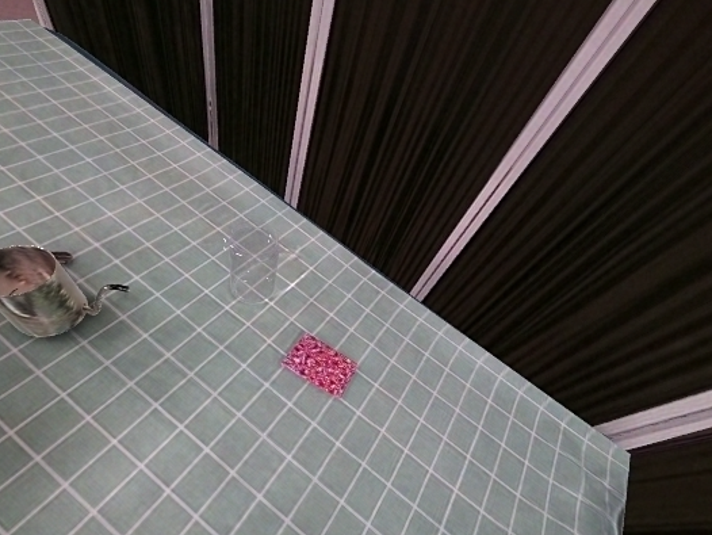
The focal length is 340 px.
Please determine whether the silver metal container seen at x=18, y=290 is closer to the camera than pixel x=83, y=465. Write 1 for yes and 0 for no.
0
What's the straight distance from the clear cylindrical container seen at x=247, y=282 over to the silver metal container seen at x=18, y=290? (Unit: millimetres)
From the clear cylindrical container seen at x=247, y=282 to the silver metal container seen at x=18, y=290 it is 251 millimeters.
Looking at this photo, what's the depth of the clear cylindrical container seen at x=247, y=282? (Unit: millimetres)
From where the picture was taken, the clear cylindrical container seen at x=247, y=282 is about 449 millimeters away.
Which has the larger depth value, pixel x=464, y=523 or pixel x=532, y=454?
In this photo, of pixel x=464, y=523 and pixel x=532, y=454, the more distant one is pixel x=532, y=454.
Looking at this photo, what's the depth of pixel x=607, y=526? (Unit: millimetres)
The estimated depth of pixel x=607, y=526 from the camera is 425 millimeters.
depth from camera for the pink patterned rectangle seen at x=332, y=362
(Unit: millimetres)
Along the camera's viewing axis, the pink patterned rectangle seen at x=332, y=362 is 468 millimeters out.
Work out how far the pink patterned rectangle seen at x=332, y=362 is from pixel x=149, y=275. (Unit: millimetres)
The actual distance between the pink patterned rectangle seen at x=332, y=362 and pixel x=149, y=275 is close to 281 millimeters.
